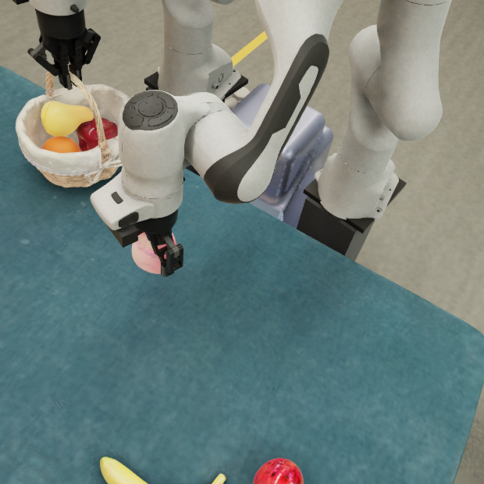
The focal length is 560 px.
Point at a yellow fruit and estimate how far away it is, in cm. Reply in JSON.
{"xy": [58, 119], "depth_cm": 110.8}
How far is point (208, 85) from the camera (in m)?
1.34
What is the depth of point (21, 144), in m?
1.06
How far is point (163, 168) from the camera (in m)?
0.75
